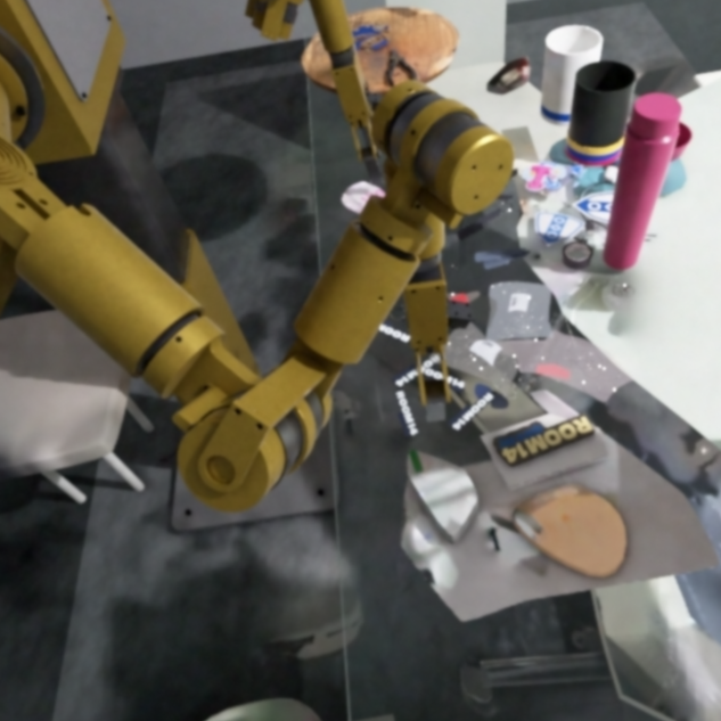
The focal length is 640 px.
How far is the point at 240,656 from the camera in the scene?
1505mm

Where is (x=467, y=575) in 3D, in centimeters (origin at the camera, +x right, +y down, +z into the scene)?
(13.5, 26.6, 78.0)

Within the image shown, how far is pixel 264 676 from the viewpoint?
1.47m

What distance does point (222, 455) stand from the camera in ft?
1.53

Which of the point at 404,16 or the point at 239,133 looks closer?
the point at 404,16

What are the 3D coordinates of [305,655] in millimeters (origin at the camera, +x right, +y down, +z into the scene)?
(-122, 686, 1484)

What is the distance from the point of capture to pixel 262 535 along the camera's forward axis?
1674 millimetres

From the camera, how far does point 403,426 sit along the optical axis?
3.010 feet

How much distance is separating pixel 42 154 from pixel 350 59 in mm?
486

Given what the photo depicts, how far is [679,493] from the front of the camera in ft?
2.62

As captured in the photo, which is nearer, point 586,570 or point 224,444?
point 224,444

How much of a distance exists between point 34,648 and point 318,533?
73.6 cm

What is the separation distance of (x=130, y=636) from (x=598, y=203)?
1.44m

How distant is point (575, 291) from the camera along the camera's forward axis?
3.331 feet

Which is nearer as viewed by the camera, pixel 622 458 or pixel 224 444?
pixel 224 444

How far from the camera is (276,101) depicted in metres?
2.88

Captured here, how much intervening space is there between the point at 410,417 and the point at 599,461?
267mm
